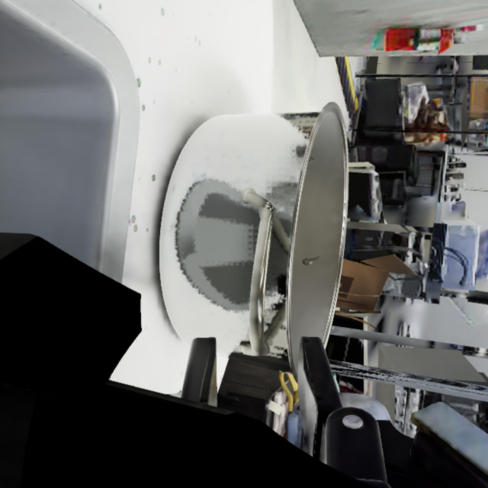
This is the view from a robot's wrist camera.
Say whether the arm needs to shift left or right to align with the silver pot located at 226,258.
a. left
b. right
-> a
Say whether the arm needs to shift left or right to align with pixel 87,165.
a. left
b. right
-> a
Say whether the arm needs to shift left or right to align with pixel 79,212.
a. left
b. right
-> a
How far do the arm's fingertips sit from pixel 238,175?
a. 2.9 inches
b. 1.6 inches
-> a
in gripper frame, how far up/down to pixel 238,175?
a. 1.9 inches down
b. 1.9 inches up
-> b
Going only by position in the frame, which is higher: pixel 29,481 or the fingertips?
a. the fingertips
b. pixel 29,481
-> a
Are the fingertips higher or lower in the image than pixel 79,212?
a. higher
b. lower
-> b
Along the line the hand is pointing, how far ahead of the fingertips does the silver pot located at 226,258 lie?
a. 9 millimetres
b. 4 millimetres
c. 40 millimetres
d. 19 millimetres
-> c
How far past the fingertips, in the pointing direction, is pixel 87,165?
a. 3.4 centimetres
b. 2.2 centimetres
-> a
